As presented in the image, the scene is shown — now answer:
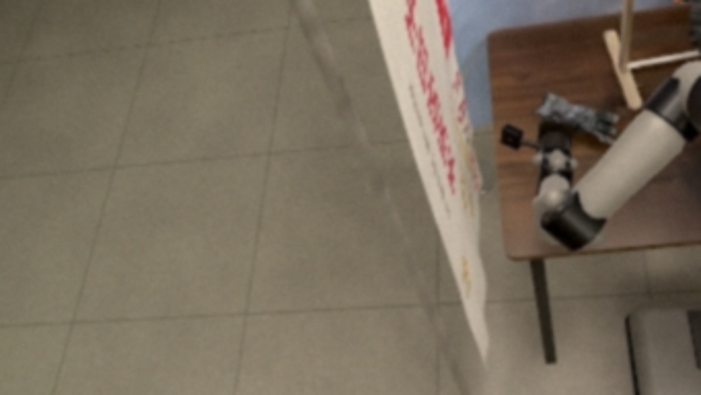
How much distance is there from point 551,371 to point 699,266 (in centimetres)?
51.8

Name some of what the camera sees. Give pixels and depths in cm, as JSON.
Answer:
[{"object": "gray striped glove", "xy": [549, 103], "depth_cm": 172.2}]

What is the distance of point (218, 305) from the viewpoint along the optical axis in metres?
2.607

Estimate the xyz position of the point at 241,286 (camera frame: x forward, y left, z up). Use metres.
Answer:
(2.621, 0.345, -0.280)

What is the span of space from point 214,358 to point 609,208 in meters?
1.611

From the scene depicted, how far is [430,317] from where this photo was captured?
1529mm

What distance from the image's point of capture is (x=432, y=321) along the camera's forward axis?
5.071 ft

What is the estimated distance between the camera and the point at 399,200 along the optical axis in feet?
8.655

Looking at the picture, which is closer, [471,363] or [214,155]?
[471,363]

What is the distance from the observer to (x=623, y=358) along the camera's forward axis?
2.205 m

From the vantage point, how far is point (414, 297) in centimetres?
245.2

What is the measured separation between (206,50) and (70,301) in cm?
109.5

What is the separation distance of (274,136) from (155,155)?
45.8 centimetres

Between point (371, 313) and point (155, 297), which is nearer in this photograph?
point (371, 313)

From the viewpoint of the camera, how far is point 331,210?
8.803ft

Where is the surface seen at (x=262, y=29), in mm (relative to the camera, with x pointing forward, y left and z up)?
(3206, 352, 668)

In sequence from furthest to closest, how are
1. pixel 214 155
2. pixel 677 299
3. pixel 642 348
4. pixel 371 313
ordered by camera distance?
pixel 214 155 > pixel 371 313 > pixel 677 299 > pixel 642 348

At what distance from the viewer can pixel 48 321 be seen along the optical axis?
2737mm
